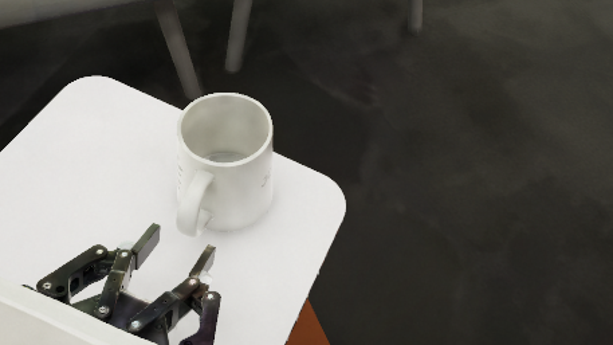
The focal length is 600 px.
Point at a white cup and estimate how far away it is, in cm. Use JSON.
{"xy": [211, 173], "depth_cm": 53.1}
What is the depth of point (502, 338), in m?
1.206
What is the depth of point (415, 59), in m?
1.700
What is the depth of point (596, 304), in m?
1.270
